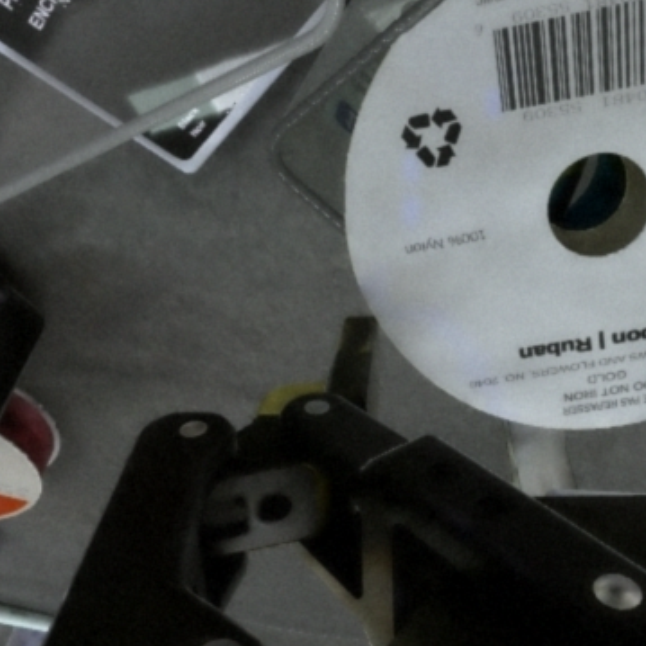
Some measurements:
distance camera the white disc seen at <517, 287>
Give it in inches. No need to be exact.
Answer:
Roughly 6 in
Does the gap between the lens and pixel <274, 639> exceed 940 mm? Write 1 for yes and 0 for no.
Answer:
0
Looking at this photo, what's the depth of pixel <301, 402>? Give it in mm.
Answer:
Roughly 117 mm
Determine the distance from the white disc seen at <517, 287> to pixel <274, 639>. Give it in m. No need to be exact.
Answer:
Roughly 0.48 m
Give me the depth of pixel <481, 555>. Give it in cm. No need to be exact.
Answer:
Roughly 8 cm
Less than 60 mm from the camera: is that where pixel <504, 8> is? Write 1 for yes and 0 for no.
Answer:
0
